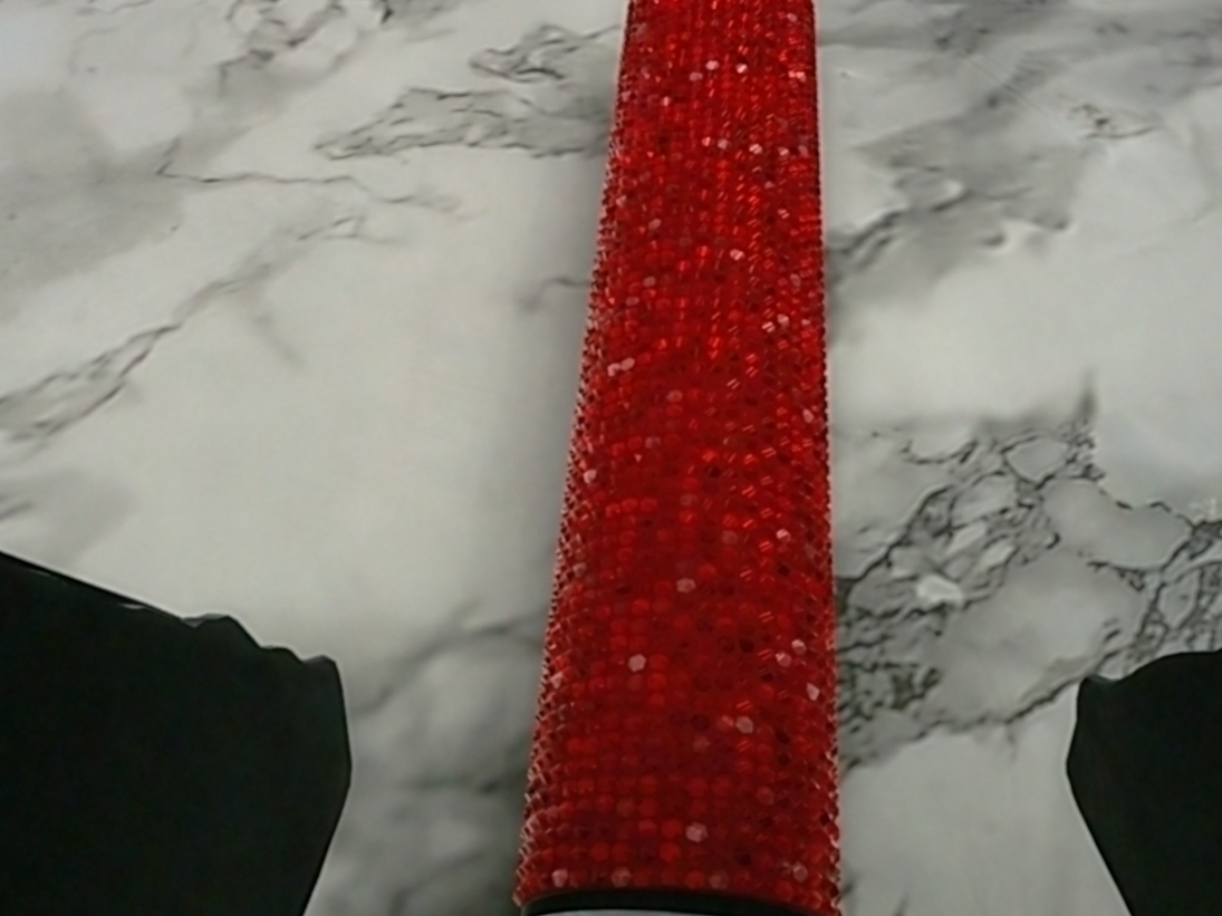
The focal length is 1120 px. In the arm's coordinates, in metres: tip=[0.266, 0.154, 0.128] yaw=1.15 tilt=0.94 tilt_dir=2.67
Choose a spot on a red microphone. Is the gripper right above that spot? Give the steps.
Red microphone: at (689, 391)
Where the gripper would land: (666, 751)
Gap right in the picture ≈ 0.004 m
Gap up in the picture ≈ 0.051 m
Picture right, in the arm's axes = (cos(yaw), sin(yaw)) = (cos(1.15), sin(1.15)) = (0.408, 0.913)
Picture up, in the arm's axes = (-sin(yaw), cos(yaw)) = (-0.913, 0.408)
Move = gap right * picture right + gap up * picture up = 0.004 * (0.408, 0.913) + 0.051 * (-0.913, 0.408) = (-0.045, 0.024) m
New position = tip + move = (0.266, 0.154) + (-0.045, 0.024) = (0.221, 0.178) m
Distance to move = sqrt((-0.045)^2 + 0.024^2) = 0.051 m
Lined up (within 0.02 m)? 0.051 >= 0.02, so no
